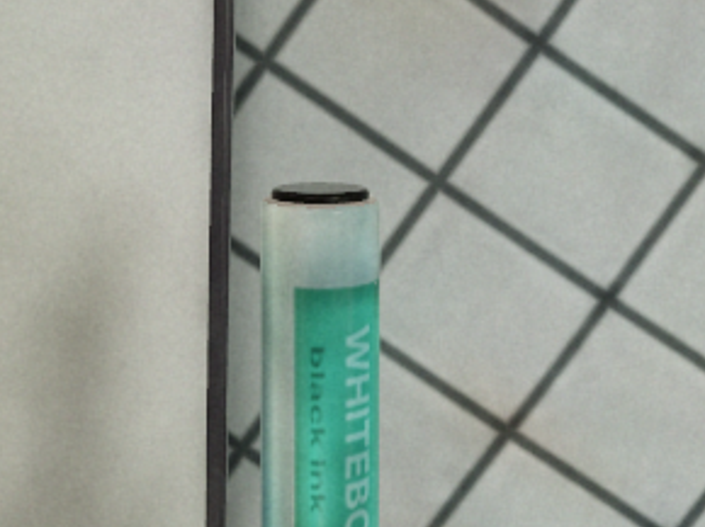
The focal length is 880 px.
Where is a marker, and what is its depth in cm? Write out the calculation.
Pixel: (331, 460)
Endpoints: (260, 473), (379, 473)
Apparent size = 379 - 260 = 119 px
Actual size ~ 1.5 cm
Depth = focal length * actual size / apparent size = 880 * 1.5 / 119 = 11.1 cm
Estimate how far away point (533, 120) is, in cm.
19.7
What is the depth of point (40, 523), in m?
0.195
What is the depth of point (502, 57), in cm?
19.6
